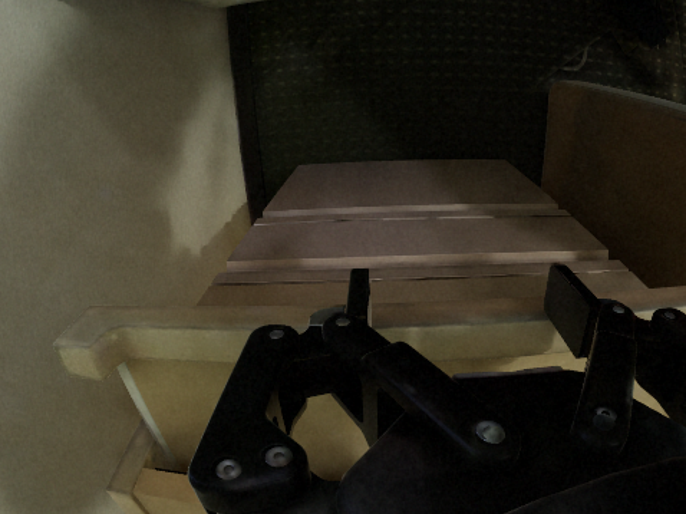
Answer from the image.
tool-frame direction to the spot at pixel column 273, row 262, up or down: down
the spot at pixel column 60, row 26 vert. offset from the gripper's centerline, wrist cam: up: 15.9 centimeters
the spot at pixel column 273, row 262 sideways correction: left: 13.3 centimeters
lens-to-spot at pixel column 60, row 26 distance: 22.8 centimeters
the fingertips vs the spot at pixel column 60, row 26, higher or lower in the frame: lower
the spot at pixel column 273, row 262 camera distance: 38.5 centimeters
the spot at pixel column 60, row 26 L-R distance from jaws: left: 29.2 centimeters
